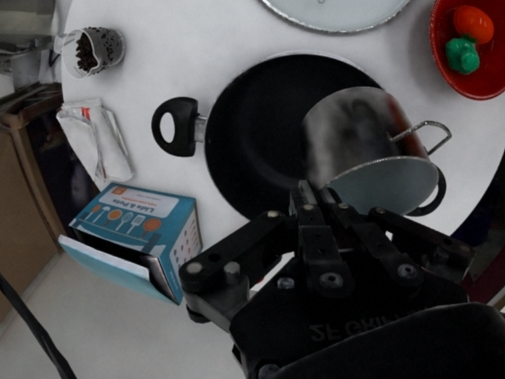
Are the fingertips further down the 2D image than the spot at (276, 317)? No.
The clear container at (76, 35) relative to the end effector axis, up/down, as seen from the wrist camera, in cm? Offset is 17.2 cm up.
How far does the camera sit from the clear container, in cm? Approximately 29.4 cm.
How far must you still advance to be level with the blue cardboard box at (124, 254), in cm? 15.5 cm.
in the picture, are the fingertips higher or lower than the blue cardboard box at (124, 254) The fingertips are higher in the picture.
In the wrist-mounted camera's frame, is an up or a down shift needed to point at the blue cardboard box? Down, toward the blue cardboard box.
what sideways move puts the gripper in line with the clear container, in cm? Close to 32.6 cm to the left.
